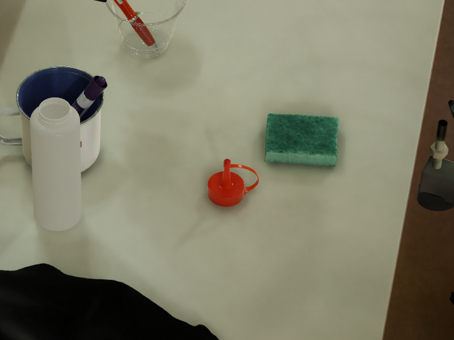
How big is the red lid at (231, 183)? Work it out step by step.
Physical span ≈ 5.5 cm
Edges: (215, 204), (245, 166)
Apparent span = sqrt((245 - 215)^2 + (204 - 166)^2) = 48 px
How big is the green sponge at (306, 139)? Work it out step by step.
Physical span ≈ 8.0 cm
Edges: (265, 137), (337, 141)
Apparent span = sqrt((337 - 265)^2 + (141 - 137)^2) = 72 px
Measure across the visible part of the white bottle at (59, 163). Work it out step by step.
Physical span ≈ 5.2 cm
Edges: (31, 164), (80, 163)
Apparent span = sqrt((80 - 31)^2 + (164 - 163)^2) = 49 px
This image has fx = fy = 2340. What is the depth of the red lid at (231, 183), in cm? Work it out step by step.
Distance from the camera = focal length * physical span / apparent span = 2340 * 5.5 / 48 = 268.1 cm
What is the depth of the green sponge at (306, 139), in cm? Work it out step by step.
Distance from the camera = focal length * physical span / apparent span = 2340 * 8.0 / 72 = 260.0 cm
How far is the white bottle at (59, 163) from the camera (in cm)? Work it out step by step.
Distance from the camera = focal length * physical span / apparent span = 2340 * 5.2 / 49 = 248.3 cm
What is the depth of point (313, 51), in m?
2.76
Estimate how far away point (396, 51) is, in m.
2.76
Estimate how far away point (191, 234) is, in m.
2.56
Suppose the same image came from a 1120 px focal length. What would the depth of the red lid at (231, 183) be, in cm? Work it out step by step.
Distance from the camera = focal length * physical span / apparent span = 1120 * 5.5 / 48 = 128.3 cm
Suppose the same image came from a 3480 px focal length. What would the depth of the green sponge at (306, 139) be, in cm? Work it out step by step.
Distance from the camera = focal length * physical span / apparent span = 3480 * 8.0 / 72 = 386.7 cm
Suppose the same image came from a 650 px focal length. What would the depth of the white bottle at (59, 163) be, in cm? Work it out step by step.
Distance from the camera = focal length * physical span / apparent span = 650 * 5.2 / 49 = 69.0 cm
